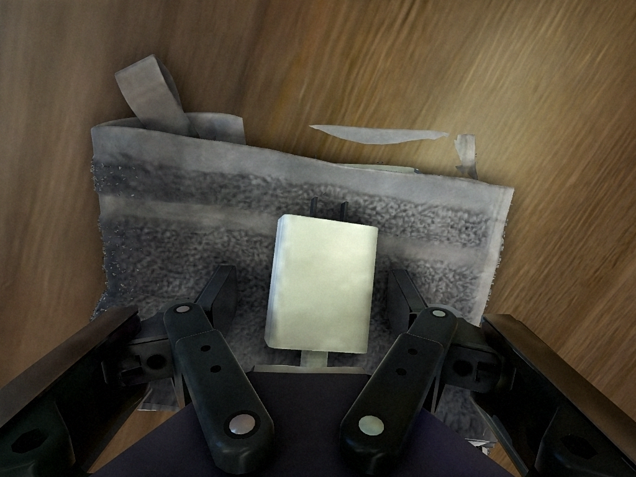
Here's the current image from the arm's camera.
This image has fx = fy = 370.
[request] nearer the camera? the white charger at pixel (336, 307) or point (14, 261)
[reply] white charger at pixel (336, 307)
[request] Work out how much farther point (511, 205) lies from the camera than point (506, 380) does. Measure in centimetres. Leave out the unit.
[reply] 5.6
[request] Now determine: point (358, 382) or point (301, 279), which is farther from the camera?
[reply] point (301, 279)
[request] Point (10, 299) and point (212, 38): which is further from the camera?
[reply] point (10, 299)
